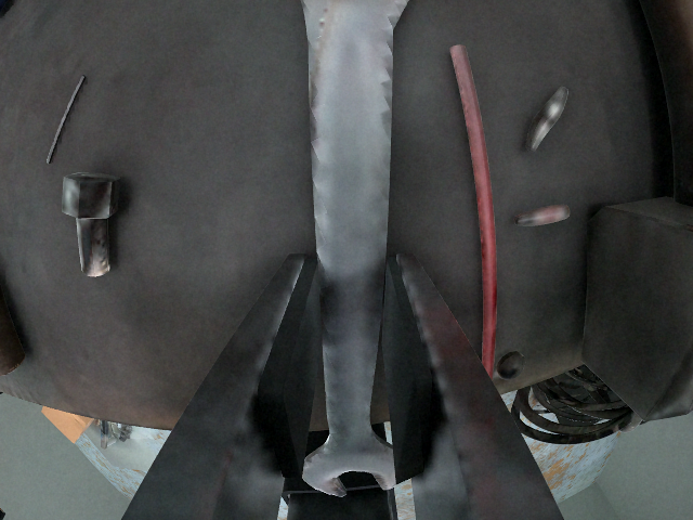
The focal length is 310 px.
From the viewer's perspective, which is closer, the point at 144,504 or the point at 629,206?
the point at 144,504

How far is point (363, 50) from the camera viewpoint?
5.4 centimetres

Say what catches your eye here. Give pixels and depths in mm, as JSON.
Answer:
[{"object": "short silver bolt", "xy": [81, 187], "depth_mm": 52}, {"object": "small pinkish-grey cylinder", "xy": [560, 213], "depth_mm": 65}, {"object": "thin red rod", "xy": [461, 67], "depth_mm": 56}, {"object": "silver open end wrench", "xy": [363, 55], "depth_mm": 55}]

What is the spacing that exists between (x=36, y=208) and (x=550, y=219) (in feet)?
0.519

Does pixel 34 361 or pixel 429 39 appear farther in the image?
pixel 34 361

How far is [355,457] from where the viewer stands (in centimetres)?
8.7

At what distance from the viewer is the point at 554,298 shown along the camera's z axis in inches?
3.04

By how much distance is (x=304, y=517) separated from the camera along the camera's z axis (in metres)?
0.264

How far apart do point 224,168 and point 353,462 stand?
3.83 inches

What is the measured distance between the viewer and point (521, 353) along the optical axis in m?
0.082

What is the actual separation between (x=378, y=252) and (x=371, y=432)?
5.8 cm

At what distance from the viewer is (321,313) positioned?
2.85 inches

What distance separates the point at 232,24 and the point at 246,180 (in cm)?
4.0

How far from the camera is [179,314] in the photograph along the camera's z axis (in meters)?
0.077

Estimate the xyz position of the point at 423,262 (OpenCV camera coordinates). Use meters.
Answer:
(0.019, 0.001, 0.073)

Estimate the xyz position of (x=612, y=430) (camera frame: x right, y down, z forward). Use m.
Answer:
(0.814, 0.522, 0.584)

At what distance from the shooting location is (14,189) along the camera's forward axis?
63 mm

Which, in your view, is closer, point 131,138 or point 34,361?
point 131,138
